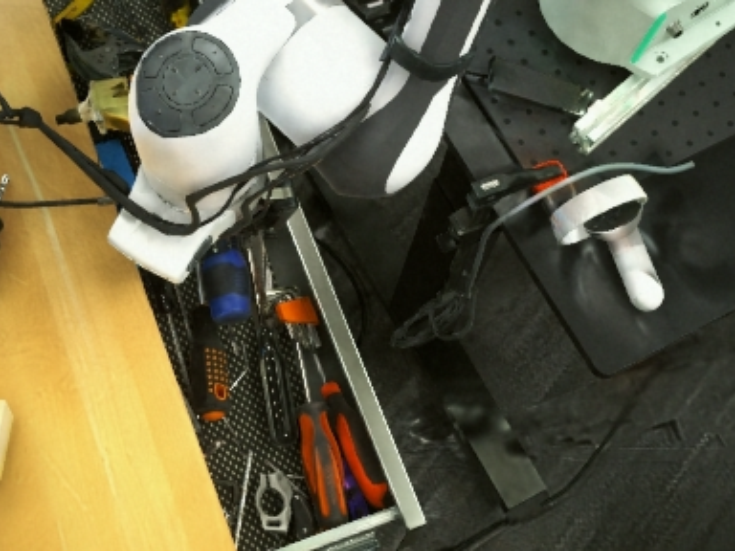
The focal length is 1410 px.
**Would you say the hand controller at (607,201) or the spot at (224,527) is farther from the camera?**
The hand controller at (607,201)

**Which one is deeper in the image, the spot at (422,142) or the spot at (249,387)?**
The spot at (249,387)

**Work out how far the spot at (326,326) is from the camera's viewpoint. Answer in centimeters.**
122cm

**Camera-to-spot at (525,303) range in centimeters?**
214cm

